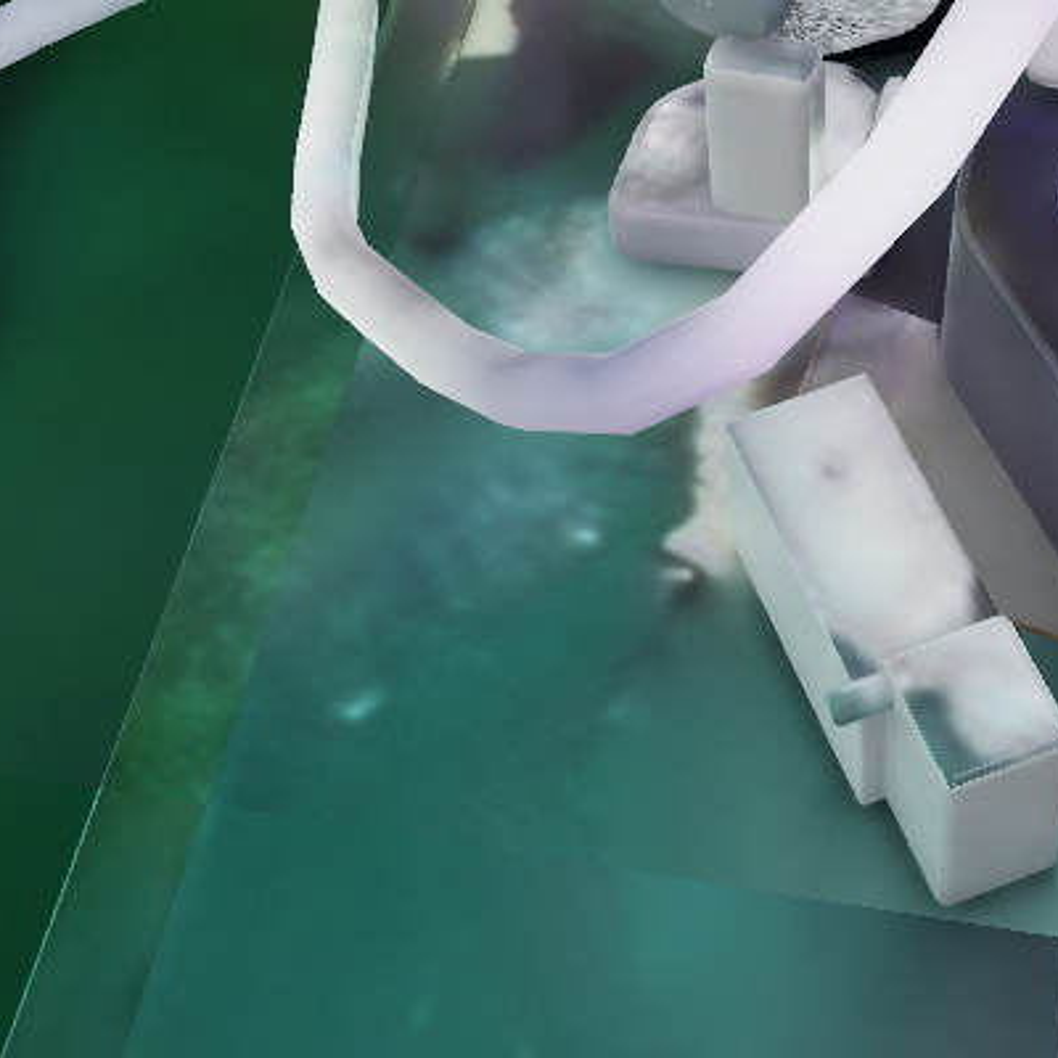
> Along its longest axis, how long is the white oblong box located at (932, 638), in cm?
17.4 cm.
